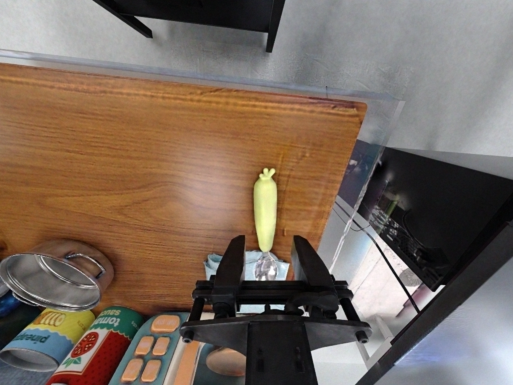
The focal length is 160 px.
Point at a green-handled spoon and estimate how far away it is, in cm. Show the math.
Location: (261, 207)
Edges: (255, 224), (275, 224)
Size in the image = 275 - 255 = 20 px
Actual size ≈ 2.1 cm
Depth = focal length × actual size / size in the image = 160 × 2.1 / 20 = 16.8 cm
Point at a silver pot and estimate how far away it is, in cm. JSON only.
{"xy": [54, 281], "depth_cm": 21.5}
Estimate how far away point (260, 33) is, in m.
0.626
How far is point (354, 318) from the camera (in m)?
0.091
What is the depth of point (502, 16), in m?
0.607
